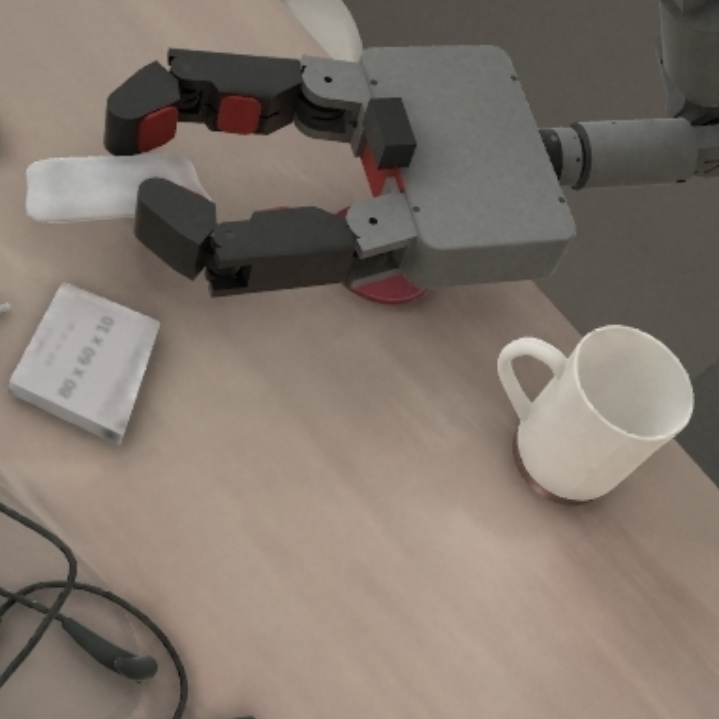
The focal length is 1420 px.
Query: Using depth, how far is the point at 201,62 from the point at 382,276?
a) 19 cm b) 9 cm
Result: a
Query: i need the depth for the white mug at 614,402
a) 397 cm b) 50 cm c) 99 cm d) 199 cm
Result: c
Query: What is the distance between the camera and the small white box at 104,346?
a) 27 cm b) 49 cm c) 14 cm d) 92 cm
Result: d
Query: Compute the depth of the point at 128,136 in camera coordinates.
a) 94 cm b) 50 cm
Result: a
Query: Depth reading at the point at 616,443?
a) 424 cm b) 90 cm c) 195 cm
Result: b
